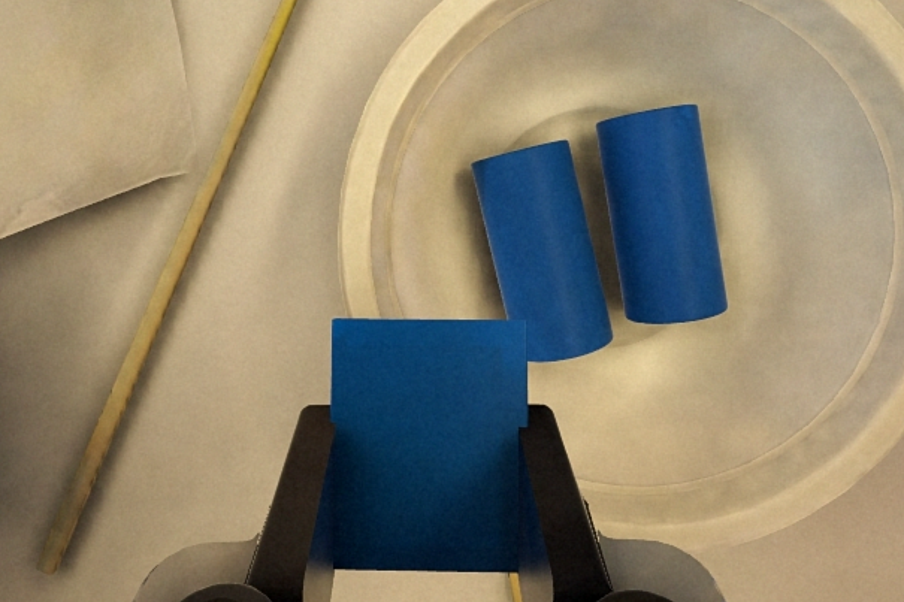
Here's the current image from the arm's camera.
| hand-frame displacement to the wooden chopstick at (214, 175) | left 0.068 m, up 0.023 m and forward 0.116 m |
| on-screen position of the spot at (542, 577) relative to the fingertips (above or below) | below |
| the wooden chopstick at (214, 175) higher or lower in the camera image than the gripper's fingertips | higher |
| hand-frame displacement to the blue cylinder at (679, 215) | right 0.071 m, up 0.018 m and forward 0.084 m |
